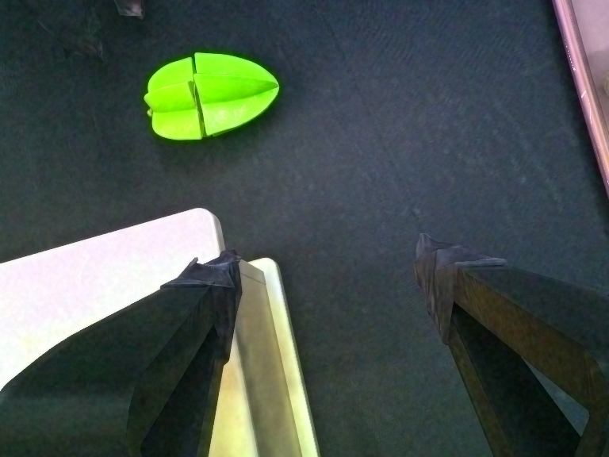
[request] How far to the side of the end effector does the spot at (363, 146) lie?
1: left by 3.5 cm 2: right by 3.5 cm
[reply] 2: right by 3.5 cm
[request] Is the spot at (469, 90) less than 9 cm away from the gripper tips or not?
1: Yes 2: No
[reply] 2: No
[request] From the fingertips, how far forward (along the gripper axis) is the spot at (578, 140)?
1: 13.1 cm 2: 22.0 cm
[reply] 1: 13.1 cm
